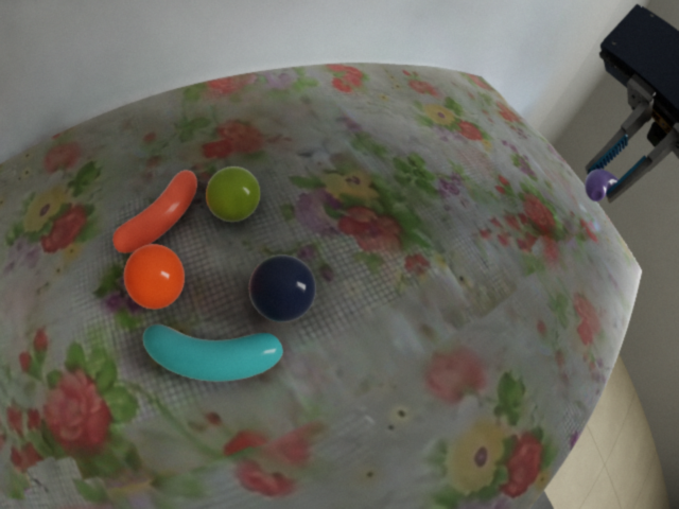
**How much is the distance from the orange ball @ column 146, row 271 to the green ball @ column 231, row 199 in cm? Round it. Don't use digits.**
six centimetres

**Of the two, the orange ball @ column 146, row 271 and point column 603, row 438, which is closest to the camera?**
the orange ball @ column 146, row 271

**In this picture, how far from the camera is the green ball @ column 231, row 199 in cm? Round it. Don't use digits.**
fifteen centimetres

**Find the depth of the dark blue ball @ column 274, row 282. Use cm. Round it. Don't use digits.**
twelve centimetres

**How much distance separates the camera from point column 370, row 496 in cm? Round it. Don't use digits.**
eleven centimetres

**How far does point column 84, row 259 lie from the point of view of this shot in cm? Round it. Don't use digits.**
fourteen centimetres

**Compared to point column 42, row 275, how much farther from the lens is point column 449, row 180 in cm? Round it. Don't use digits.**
twelve centimetres

